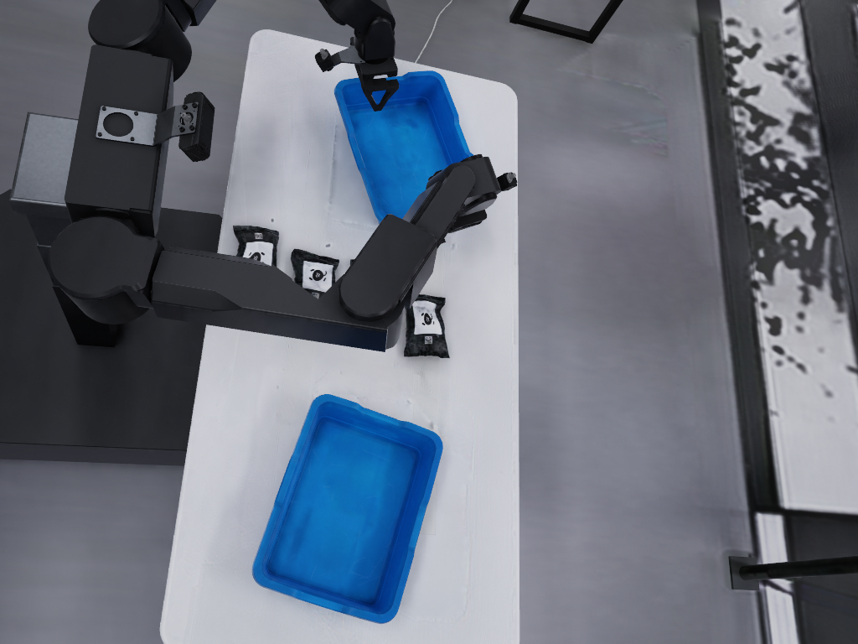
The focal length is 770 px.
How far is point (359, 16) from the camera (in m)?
1.272
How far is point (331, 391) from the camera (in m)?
1.360
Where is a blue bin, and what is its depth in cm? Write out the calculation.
Pixel: (374, 486)
Endpoints: (319, 606), (383, 414)
Size in pixels = √((383 - 319)² + (606 - 414)²) = 202 px
True size ≈ 31.9 cm
Depth = focal length · true size / size in pixels = 770 · 31.9 / 202 = 121.6 cm
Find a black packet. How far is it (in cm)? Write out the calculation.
Pixel: (428, 335)
Endpoints: (405, 325), (444, 326)
Size in pixels = √((444 - 405)² + (326 - 325)²) = 39 px
True size ≈ 7.5 cm
Depth = focal length · true size / size in pixels = 770 · 7.5 / 39 = 148.1 cm
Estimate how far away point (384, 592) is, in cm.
124.2
